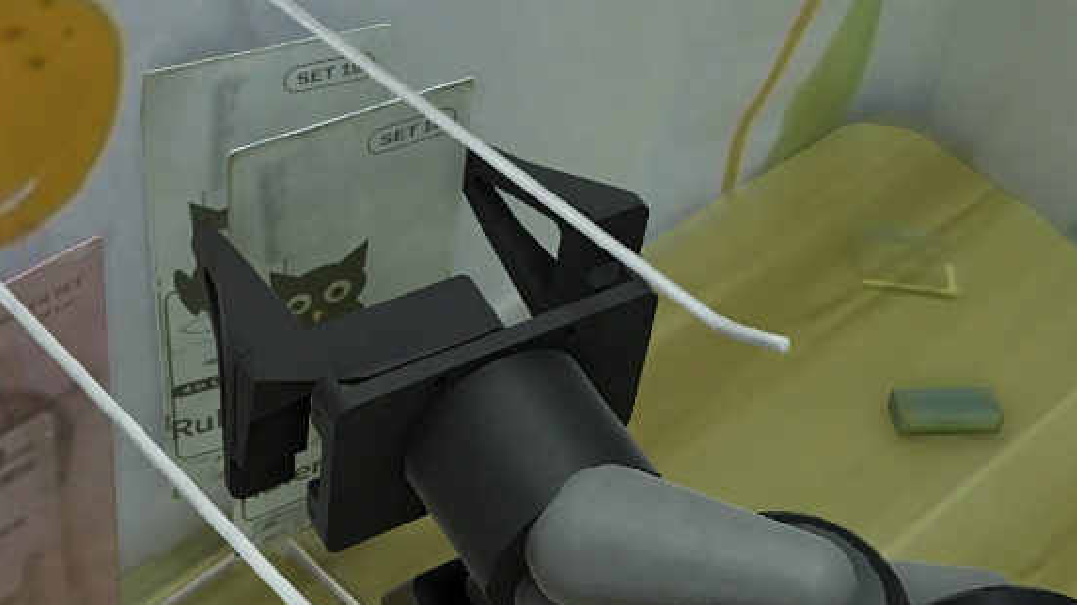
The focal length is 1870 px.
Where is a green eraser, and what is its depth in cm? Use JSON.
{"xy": [975, 413], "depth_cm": 82.8}
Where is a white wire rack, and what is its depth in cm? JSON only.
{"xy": [276, 580], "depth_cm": 41.0}
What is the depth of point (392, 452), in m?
0.51
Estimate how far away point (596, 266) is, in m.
0.55
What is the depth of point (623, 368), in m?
0.54
